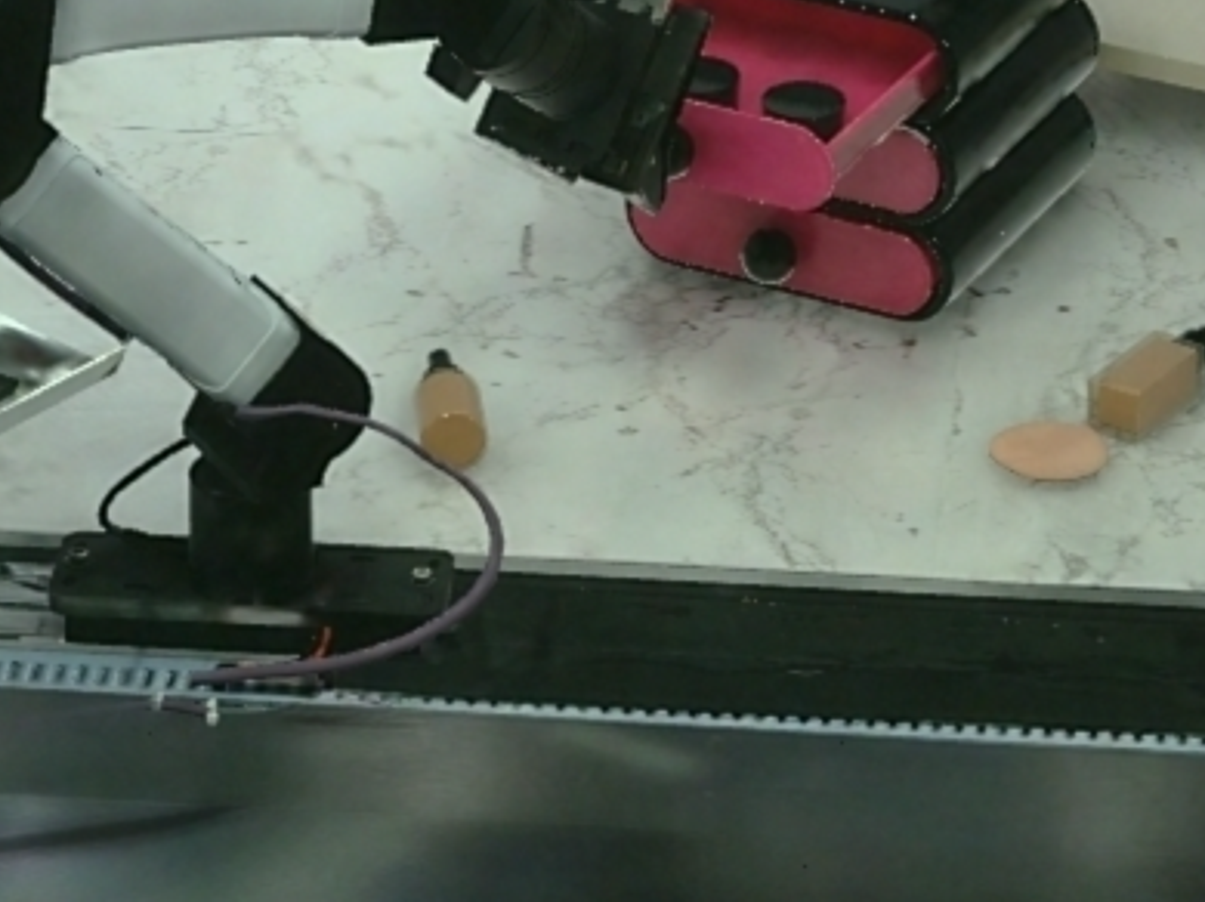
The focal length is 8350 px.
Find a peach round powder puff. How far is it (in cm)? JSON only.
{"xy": [1082, 455], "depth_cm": 436.7}
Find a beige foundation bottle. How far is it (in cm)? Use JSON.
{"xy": [1116, 396], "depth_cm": 438.7}
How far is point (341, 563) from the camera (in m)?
4.220
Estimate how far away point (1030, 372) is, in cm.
446.8
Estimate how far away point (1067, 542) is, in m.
4.303
